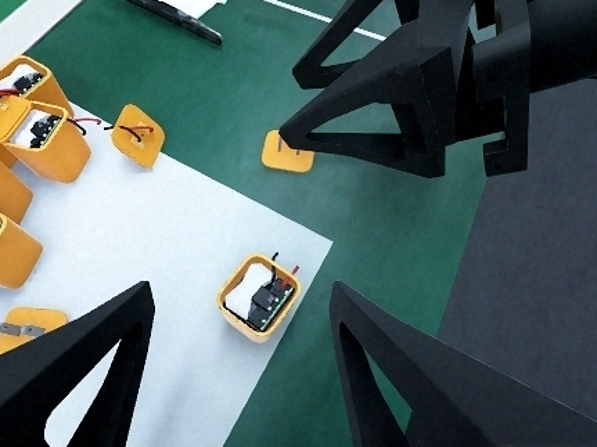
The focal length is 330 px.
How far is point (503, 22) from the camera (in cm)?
9.3
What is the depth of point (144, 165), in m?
0.21
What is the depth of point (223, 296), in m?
0.16
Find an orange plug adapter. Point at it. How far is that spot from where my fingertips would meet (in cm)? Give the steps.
Where the fingertips would meet: at (241, 295), depth ~ 12.0 cm
Orange plug adapter: at (254, 303), depth ~ 15.7 cm
Ahead = object depth - fingertip depth = 15.7 - 12.0 = 3.7 cm
Right of the fingertips ~ 0.5 cm
Down from the fingertips ~ 0.8 cm
Distance = sqrt(ahead**2 + right**2 + down**2) = sqrt(3.7**2 + 0.5**2 + 0.8**2) = 3.8 cm
